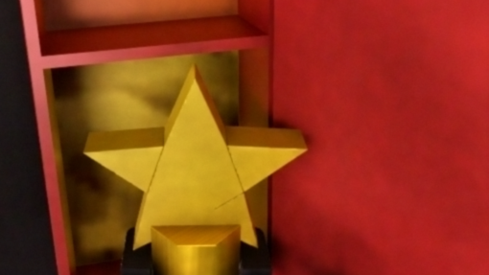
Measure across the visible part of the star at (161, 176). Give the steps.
Actual span ≈ 4.6 cm
Edges: (86, 142), (252, 219)
Span in pixels = √((252 − 86)² + (219 − 142)²) = 183 px
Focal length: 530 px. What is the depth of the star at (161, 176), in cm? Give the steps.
Distance = focal length × actual span / span in pixels = 530 × 4.6 / 183 = 13.3 cm
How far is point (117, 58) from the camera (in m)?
0.128
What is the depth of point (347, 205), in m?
0.128
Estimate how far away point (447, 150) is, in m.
0.106
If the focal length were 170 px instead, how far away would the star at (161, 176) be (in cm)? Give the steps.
Distance = focal length × actual span / span in pixels = 170 × 4.6 / 183 = 4.3 cm
